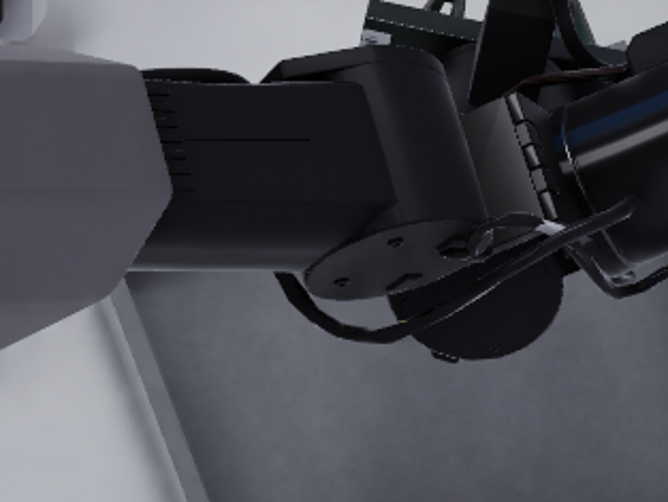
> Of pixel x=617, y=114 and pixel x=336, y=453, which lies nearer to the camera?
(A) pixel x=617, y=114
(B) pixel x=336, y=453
(A) pixel x=617, y=114
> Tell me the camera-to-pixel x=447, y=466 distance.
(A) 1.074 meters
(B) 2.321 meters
(A) 1.074 meters
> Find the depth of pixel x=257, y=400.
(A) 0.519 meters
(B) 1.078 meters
(B) 1.078 meters
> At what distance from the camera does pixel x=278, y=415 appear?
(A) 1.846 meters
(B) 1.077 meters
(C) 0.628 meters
(B) 1.077 meters
